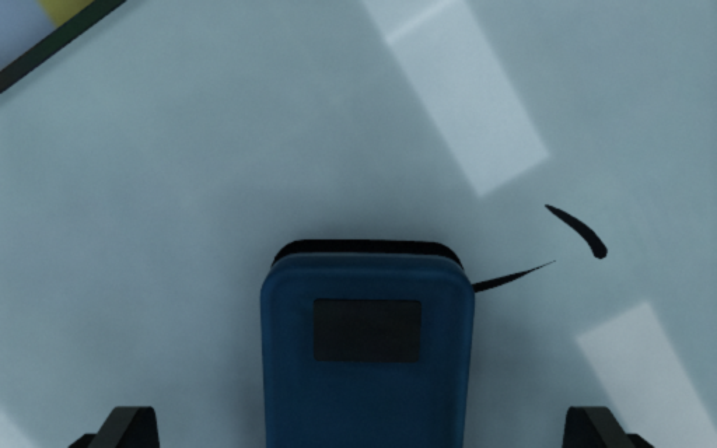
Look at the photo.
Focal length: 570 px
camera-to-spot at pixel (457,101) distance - 15 cm.
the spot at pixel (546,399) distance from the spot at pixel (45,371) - 16 cm.
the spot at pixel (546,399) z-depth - 18 cm.
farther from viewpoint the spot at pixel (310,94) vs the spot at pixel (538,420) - The spot at pixel (538,420).
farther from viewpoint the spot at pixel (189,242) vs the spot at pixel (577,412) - The spot at pixel (189,242).
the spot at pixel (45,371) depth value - 18 cm.
